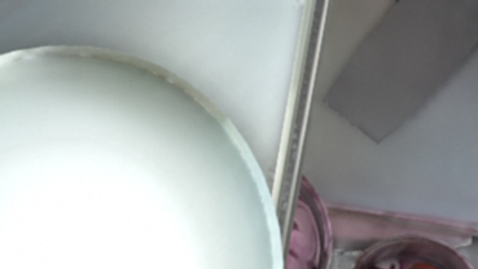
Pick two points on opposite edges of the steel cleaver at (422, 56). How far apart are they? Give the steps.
Physical span: about 8.0 cm
Endpoints: (381, 22), (446, 76)
Span in the image = sqrt((446 - 381)^2 + (76 - 22)^2) = 85 px
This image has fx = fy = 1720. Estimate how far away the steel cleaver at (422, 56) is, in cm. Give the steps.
Distance from the camera = focal length * physical span / span in the image = 1720 * 8.0 / 85 = 161.9 cm
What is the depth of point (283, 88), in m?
0.835
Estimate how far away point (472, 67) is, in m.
1.598
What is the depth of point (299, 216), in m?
1.479
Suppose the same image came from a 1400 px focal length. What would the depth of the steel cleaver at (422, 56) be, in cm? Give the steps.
Distance from the camera = focal length * physical span / span in the image = 1400 * 8.0 / 85 = 131.8 cm
